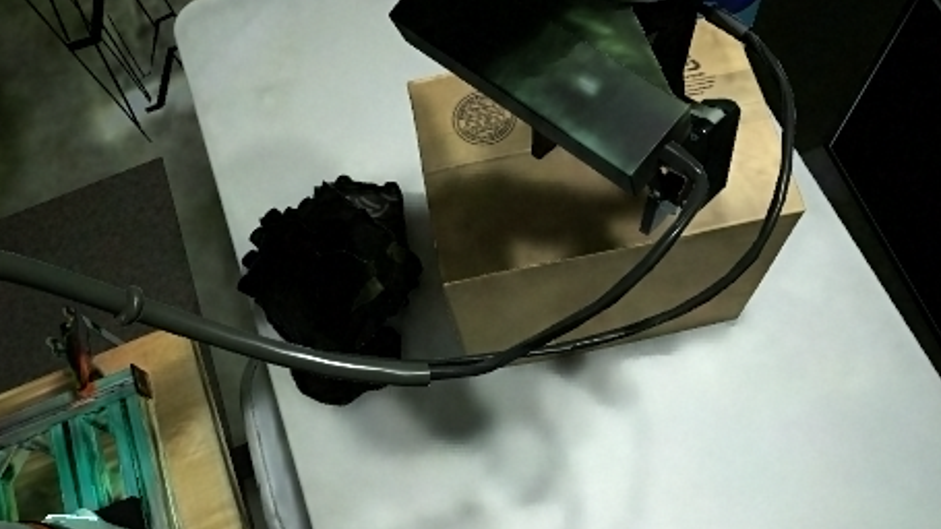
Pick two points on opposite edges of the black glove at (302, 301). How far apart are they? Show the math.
Real size ≈ 9.5 cm
Opposite edges: (284, 330), (334, 252)
Size in the image = √((334 - 284)² + (330 - 252)²) = 93 px
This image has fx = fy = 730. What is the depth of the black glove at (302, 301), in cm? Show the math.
Distance = focal length × real size / size in the image = 730 × 9.5 / 93 = 74.6 cm
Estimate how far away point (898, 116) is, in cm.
142.5
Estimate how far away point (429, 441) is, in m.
0.72
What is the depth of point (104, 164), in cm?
197.0
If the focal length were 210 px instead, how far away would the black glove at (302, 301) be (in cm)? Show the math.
Distance = focal length × real size / size in the image = 210 × 9.5 / 93 = 21.5 cm
